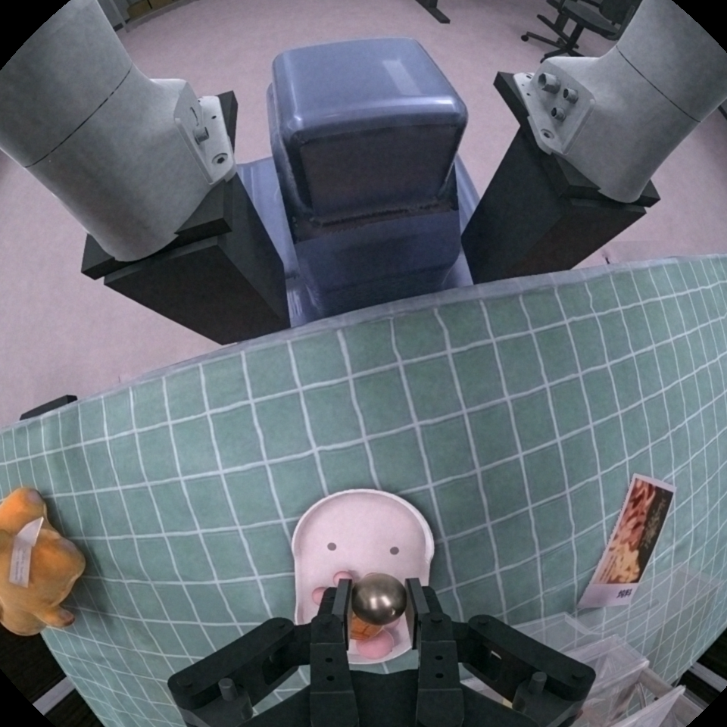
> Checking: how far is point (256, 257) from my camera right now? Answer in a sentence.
From where the picture was taken, point (256, 257) is about 40.3 cm away.
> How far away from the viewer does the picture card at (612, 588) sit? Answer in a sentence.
The distance from the camera to the picture card at (612, 588) is 21.0 cm.
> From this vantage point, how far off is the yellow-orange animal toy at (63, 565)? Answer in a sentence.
Judging by eye, the yellow-orange animal toy at (63, 565) is 17.3 cm from the camera.
